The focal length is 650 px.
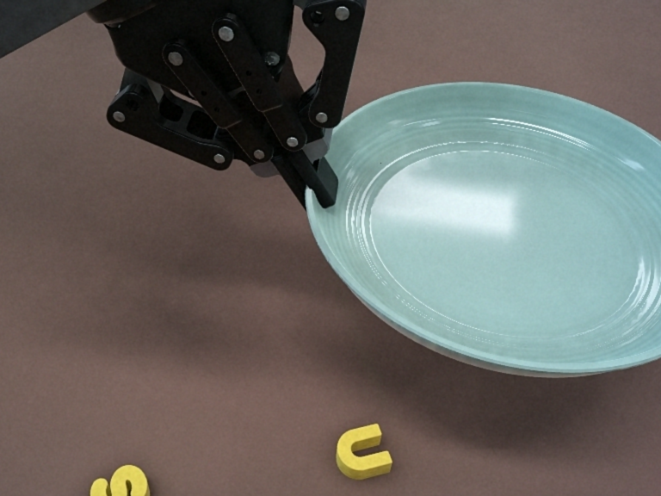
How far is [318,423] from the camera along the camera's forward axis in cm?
34.2

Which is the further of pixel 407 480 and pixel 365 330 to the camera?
pixel 365 330

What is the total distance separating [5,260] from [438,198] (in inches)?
10.90

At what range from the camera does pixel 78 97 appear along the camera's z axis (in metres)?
0.545

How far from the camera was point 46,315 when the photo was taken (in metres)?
0.382

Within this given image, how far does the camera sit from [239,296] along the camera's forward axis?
15.76 inches

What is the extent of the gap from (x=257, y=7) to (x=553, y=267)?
0.182 meters

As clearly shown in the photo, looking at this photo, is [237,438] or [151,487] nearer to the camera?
[151,487]

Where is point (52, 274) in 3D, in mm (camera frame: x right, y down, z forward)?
(-176, 17, 405)

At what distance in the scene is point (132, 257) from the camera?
1.373ft

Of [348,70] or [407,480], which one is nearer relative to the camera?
[348,70]

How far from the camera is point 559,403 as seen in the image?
0.359 metres

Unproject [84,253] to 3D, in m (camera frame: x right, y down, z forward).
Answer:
(-0.161, 0.004, 0.419)

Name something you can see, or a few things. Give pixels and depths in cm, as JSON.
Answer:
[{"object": "green plate", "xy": [512, 172], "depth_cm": 36.3}]

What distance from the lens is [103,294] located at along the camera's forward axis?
39.6 cm

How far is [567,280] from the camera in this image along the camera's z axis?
1.011 feet

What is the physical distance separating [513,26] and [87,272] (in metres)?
0.500

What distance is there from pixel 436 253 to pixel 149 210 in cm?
22.6
